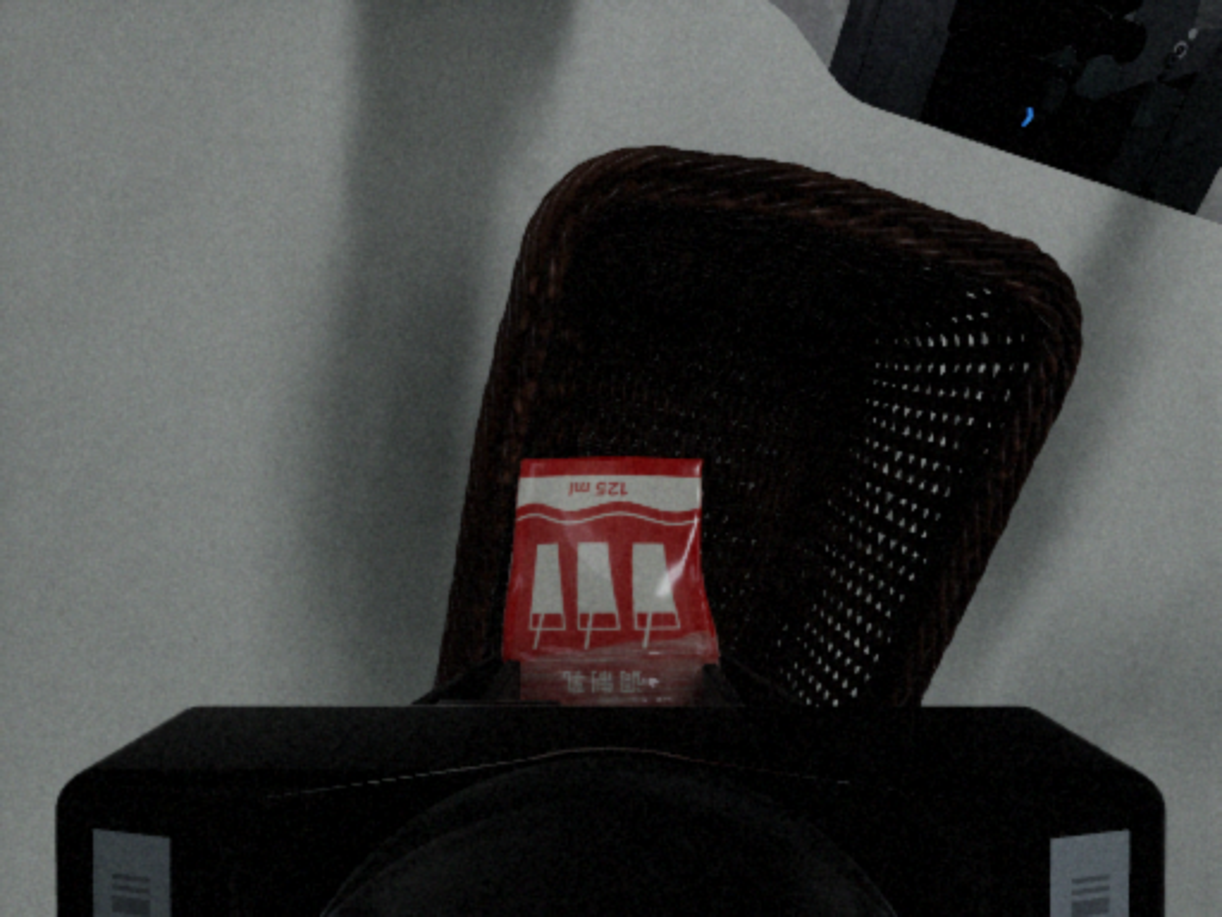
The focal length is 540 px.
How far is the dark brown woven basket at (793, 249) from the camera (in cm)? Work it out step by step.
Physical size ≈ 19.1 cm
Opposite edges: (482, 404), (1018, 492)
Apparent size = √((1018 − 482)² + (492 − 404)²) = 543 px
Depth = focal length × physical size / apparent size = 540 × 19.1 / 543 = 19.0 cm
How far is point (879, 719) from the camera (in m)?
0.06
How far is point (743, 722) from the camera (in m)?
0.06
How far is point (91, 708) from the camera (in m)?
0.30
